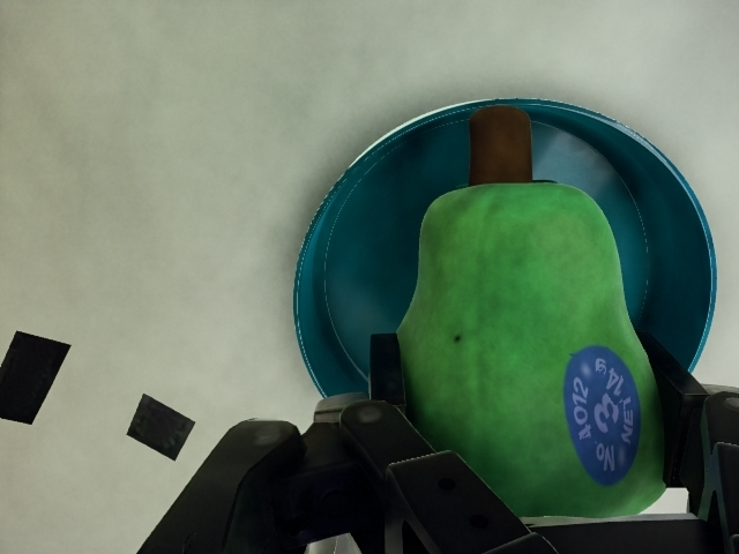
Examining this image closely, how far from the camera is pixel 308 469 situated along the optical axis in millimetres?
116

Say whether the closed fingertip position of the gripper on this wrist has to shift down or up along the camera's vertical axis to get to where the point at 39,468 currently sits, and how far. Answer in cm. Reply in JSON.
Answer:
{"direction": "down", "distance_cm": 4.6}

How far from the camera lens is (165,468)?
237 millimetres

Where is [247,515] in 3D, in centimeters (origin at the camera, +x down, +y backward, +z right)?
(3.6, -10.2, -1.9)

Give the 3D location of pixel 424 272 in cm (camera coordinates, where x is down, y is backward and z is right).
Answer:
(-0.1, -15.2, 1.3)

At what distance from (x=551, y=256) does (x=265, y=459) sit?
69 mm

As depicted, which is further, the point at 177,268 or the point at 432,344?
the point at 177,268

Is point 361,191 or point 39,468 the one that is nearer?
point 361,191

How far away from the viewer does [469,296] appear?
0.14 m

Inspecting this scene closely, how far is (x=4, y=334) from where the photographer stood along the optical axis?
0.22 metres

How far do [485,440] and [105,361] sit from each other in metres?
0.15

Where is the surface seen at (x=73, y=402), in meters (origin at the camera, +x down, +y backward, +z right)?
(0.043, -0.229, -0.102)

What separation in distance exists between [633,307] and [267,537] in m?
0.15

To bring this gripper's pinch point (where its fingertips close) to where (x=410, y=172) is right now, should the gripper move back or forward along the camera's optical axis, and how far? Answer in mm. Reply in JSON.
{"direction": "forward", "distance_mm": 28}

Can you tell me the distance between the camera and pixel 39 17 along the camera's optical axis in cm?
19.2

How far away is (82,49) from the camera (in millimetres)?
194

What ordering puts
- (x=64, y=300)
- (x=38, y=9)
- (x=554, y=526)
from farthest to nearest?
(x=64, y=300)
(x=38, y=9)
(x=554, y=526)

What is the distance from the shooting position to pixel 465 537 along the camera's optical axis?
0.281 feet

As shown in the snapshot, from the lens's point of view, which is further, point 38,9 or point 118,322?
point 118,322

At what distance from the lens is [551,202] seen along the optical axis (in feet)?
0.46

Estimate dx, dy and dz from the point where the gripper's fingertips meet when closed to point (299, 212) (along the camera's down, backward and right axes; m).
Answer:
(-0.042, -0.035, -0.056)

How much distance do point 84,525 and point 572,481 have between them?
0.642ft

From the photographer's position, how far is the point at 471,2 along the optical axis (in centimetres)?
18.8

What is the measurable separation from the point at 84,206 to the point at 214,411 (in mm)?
80

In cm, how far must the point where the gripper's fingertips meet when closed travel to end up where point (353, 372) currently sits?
6.2

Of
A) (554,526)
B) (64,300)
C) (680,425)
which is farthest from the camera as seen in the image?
(64,300)

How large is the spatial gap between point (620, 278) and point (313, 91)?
0.340 ft
